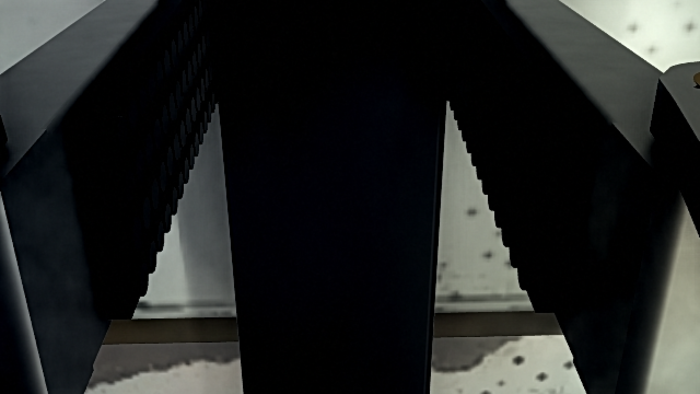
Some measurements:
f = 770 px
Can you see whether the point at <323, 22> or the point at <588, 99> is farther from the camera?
Out of the point at <323, 22> and the point at <588, 99>, the one further from the camera is the point at <323, 22>.
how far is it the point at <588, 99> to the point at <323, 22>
The point at <588, 99> and the point at <323, 22> are 5.7 cm apart.
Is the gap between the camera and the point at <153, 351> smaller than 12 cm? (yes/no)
no
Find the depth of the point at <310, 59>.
The estimated depth of the point at <310, 59> from the camera is 11.3 cm.
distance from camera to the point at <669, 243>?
The estimated depth of the point at <669, 243> from the camera is 4.9 cm.
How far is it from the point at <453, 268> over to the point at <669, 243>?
The real-world distance between the point at <453, 268> and the point at <669, 243> is approximately 12.5 cm.
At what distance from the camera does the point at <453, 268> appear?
The range from the camera to the point at <453, 268> is 17.3 cm.
